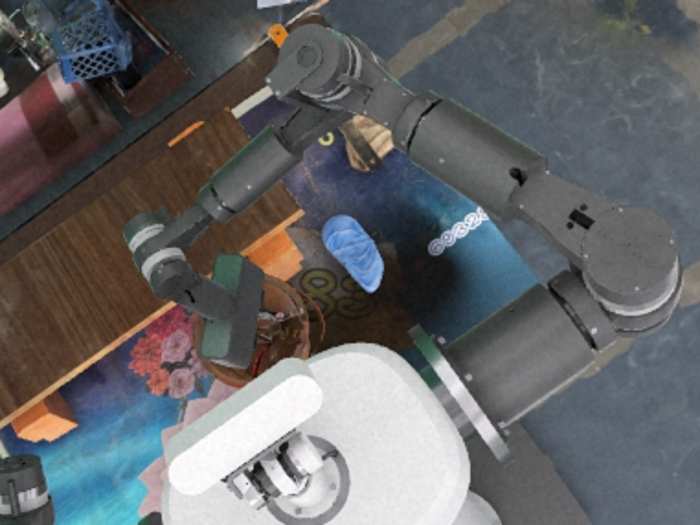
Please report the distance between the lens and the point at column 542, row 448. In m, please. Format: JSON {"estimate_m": 2.65}
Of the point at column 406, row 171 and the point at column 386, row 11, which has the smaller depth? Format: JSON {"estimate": "point at column 406, row 171"}
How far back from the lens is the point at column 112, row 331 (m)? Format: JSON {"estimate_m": 1.90}
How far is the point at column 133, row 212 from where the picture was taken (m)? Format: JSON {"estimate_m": 1.94}
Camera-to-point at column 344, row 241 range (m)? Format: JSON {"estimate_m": 1.99}
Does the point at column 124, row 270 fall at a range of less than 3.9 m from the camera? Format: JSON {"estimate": true}
